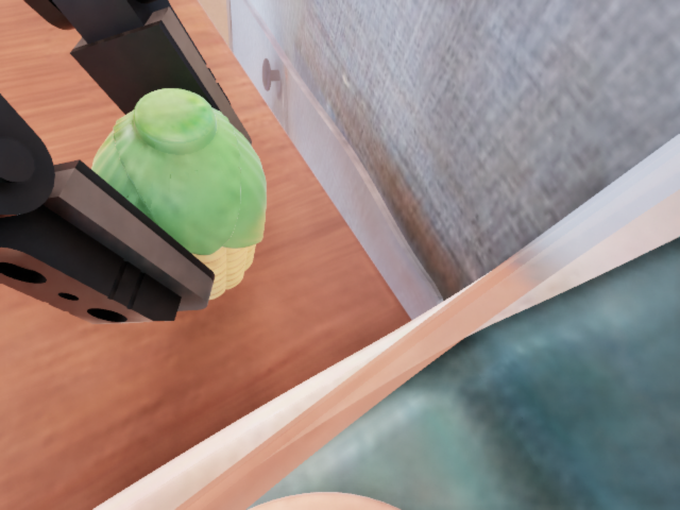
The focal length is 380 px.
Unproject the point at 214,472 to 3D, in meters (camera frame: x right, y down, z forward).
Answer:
(-0.026, 0.045, 0.080)

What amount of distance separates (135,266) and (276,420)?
0.046 metres

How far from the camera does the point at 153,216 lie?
69 millimetres

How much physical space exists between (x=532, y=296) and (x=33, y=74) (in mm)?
193

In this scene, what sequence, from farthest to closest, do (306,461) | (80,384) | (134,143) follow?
(80,384) > (306,461) > (134,143)

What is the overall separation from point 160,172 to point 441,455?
89 millimetres

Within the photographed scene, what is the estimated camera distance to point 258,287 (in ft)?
0.433

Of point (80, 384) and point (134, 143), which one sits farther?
point (80, 384)

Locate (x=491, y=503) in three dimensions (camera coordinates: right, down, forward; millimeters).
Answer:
(36, 59, 92)

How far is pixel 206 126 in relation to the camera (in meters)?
0.067

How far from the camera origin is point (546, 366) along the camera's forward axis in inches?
3.29

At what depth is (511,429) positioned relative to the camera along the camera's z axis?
98 mm

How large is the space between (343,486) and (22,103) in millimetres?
173

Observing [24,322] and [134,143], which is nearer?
[134,143]

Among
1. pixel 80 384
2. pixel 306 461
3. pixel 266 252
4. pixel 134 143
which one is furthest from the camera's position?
pixel 266 252

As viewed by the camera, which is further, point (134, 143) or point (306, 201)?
point (306, 201)

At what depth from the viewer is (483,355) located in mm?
100

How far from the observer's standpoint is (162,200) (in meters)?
0.068

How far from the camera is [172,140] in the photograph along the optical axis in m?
0.064

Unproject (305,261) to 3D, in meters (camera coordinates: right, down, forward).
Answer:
(-0.013, 0.003, 0.140)

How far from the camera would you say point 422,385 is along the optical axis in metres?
0.101

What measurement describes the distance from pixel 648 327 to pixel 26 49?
0.730 ft

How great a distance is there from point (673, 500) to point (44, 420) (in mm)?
145
